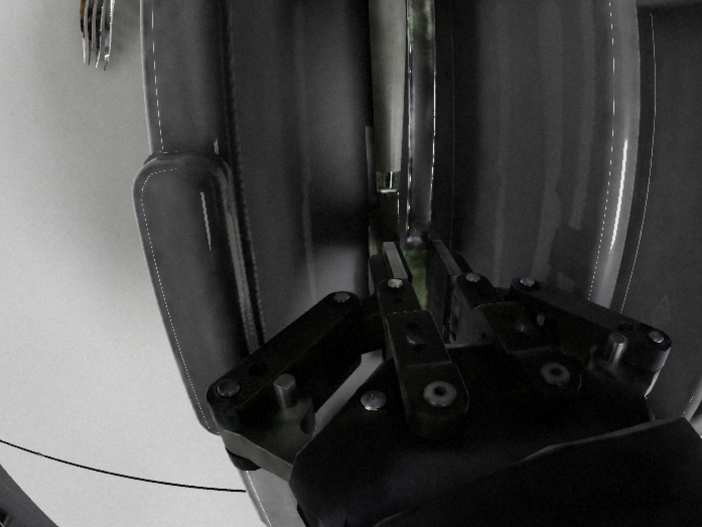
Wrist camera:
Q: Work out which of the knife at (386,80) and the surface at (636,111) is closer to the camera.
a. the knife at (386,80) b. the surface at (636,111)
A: b. the surface at (636,111)
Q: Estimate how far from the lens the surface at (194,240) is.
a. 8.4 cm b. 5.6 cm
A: a. 8.4 cm
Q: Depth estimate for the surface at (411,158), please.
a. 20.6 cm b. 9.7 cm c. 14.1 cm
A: c. 14.1 cm
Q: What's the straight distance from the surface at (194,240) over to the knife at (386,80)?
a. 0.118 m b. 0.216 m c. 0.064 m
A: a. 0.118 m
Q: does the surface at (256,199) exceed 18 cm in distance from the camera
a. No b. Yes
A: a. No
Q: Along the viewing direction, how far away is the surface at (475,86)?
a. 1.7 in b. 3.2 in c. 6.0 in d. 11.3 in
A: c. 6.0 in
